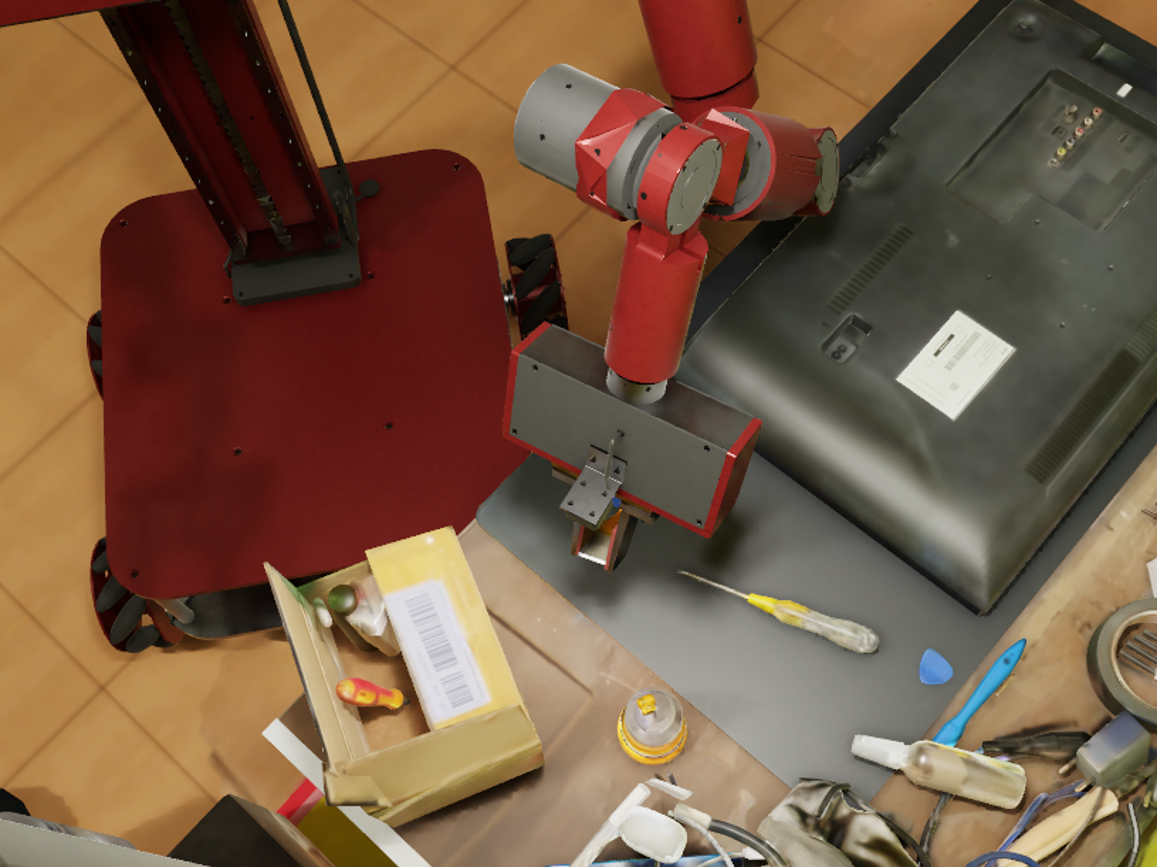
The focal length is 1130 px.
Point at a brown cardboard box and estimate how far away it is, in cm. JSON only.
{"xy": [460, 669], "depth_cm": 82.6}
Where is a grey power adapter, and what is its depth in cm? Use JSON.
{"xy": [1122, 749], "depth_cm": 86.5}
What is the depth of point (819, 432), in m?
0.949
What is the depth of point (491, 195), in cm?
196.4
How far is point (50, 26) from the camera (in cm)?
215.8
